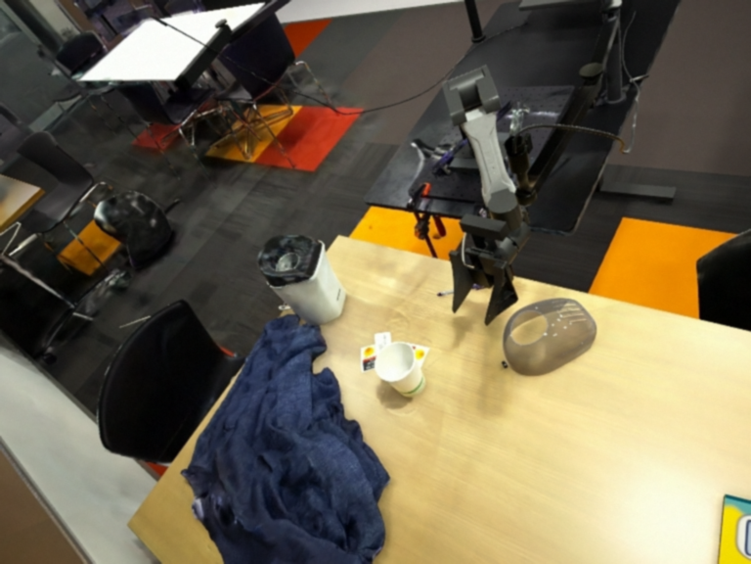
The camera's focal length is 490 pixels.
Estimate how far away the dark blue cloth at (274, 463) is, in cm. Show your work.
Physical size ~ 40.2 cm
Edges: (192, 502), (359, 424)
Apparent size = sqrt((359 - 192)**2 + (502 - 424)**2) = 184 px
Distance = focal length * physical size / apparent size = 490 * 40.2 / 184 = 107.1 cm
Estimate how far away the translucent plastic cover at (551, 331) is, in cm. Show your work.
Physical size ~ 18.4 cm
Edges: (504, 356), (589, 313)
Apparent size = sqrt((589 - 504)**2 + (356 - 313)**2) = 95 px
Distance = focal length * physical size / apparent size = 490 * 18.4 / 95 = 94.9 cm
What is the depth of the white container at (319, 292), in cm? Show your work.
Physical size ~ 25.2 cm
Edges: (280, 235), (324, 323)
Apparent size = sqrt((324 - 280)**2 + (323 - 235)**2) = 98 px
Distance = focal length * physical size / apparent size = 490 * 25.2 / 98 = 126.0 cm
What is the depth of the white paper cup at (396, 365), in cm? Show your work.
Physical size ~ 12.1 cm
Edges: (388, 344), (408, 396)
Apparent size = sqrt((408 - 388)**2 + (396 - 344)**2) = 56 px
Distance = focal length * physical size / apparent size = 490 * 12.1 / 56 = 105.9 cm
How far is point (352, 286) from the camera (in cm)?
132.8
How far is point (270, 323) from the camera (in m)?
1.34
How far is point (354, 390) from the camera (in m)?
1.12
